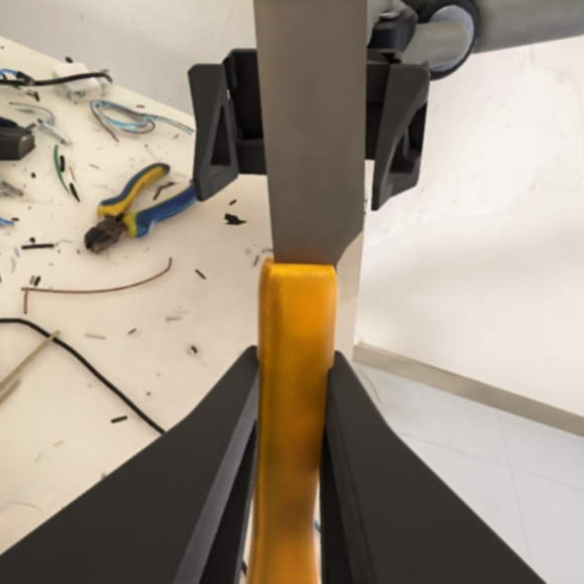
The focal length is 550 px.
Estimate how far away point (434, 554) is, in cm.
5.3
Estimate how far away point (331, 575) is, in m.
0.091
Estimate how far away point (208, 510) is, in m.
0.062
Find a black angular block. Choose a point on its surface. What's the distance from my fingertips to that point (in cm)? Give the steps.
Where the fingertips would meet: pixel (294, 369), depth ≈ 11.6 cm
Black angular block: pixel (16, 139), depth ≈ 47.8 cm
Ahead = object depth - fingertip depth = 47.8 - 11.6 = 36.2 cm
Right of the fingertips ≈ -23.7 cm
Down from the fingertips ≈ -14.8 cm
Total distance = √(ahead² + right² + down²) = √(36.2² + (-23.7)² + (-14.8)²) = 45.7 cm
